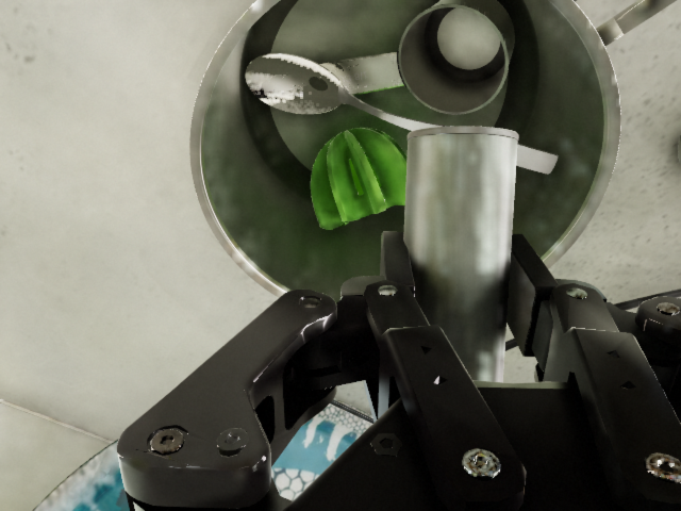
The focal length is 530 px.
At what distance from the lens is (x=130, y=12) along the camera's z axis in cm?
27.6

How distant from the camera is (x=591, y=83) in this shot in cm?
20.5

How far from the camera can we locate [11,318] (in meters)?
0.415

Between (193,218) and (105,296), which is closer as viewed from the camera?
(193,218)

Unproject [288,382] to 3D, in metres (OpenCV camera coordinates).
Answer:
(-0.013, 0.031, 0.130)

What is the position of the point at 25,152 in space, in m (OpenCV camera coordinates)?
(-0.195, -0.063, 0.326)

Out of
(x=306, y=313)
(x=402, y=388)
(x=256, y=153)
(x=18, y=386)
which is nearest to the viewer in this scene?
(x=402, y=388)

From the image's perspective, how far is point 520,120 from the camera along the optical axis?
0.298 meters

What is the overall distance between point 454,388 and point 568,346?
3.2 centimetres

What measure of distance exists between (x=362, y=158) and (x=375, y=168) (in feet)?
0.054

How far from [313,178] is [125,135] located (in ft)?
0.402

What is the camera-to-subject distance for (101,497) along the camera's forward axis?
378 mm

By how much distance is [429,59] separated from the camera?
277 mm

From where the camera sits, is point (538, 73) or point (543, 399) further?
point (538, 73)

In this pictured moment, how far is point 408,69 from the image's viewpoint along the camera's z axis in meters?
0.262

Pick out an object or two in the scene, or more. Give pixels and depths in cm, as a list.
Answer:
- spoon (267, 79): 28.2 cm
- small metal measuring cup (449, 77): 28.0 cm

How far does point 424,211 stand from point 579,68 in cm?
11.7

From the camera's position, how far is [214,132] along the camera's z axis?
230 mm
